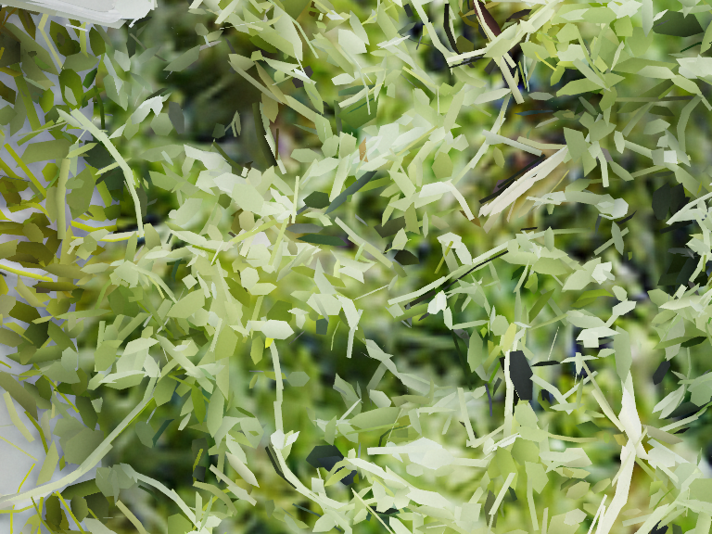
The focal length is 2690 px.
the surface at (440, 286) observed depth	72.1 centimeters
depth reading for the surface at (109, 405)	69.7 centimeters
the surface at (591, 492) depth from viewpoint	69.5 centimeters
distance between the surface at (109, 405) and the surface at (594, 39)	15.7 centimeters
